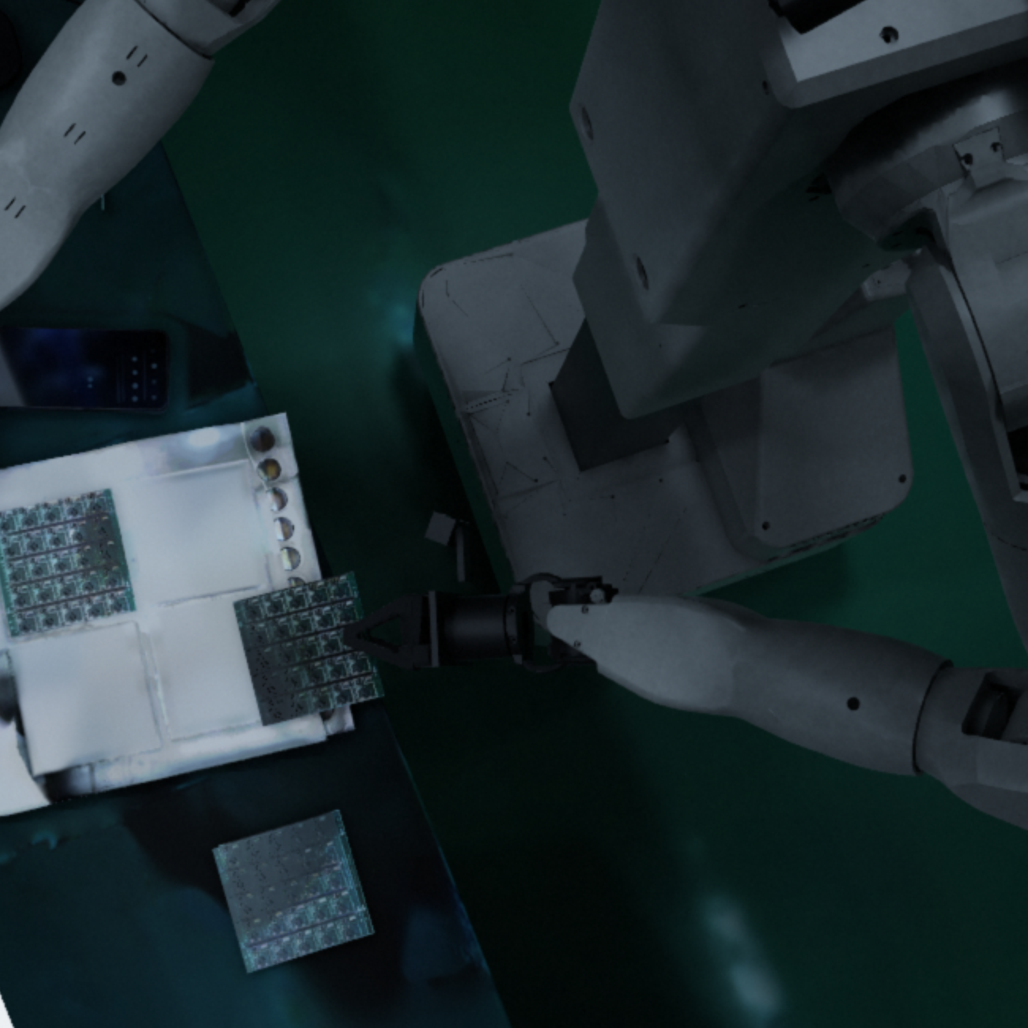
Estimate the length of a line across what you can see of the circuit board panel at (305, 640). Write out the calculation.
Actual size ≈ 11.7 cm
Edges: (292, 586), (323, 711)
Size in pixels = sqrt((323 - 292)^2 + (711 - 586)^2) = 129 px
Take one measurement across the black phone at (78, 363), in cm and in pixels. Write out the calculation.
Actual size ≈ 8.0 cm
Edges: (78, 412), (79, 327)
Size in pixels = sqrt((79 - 78)^2 + (412 - 327)^2) = 85 px
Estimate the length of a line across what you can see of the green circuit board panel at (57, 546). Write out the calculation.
Actual size ≈ 11.5 cm
Edges: (48, 501), (74, 624)
Size in pixels = sqrt((74 - 48)^2 + (624 - 501)^2) = 126 px
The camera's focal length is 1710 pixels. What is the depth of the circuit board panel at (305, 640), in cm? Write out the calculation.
Distance = focal length * actual size / size in pixels = 1710 * 11.7 / 129 = 155.1 cm
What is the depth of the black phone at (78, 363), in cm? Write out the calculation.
Distance = focal length * actual size / size in pixels = 1710 * 8.0 / 85 = 160.9 cm
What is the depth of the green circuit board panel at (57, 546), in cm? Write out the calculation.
Distance = focal length * actual size / size in pixels = 1710 * 11.5 / 126 = 156.1 cm
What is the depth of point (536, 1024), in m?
2.324
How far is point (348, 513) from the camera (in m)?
2.380
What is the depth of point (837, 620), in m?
2.429
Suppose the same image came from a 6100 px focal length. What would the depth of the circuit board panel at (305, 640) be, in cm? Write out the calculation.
Distance = focal length * actual size / size in pixels = 6100 * 11.7 / 129 = 553.3 cm
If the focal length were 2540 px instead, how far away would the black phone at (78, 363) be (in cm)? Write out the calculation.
Distance = focal length * actual size / size in pixels = 2540 * 8.0 / 85 = 239.1 cm
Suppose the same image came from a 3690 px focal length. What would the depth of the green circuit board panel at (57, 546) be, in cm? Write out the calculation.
Distance = focal length * actual size / size in pixels = 3690 * 11.5 / 126 = 336.8 cm
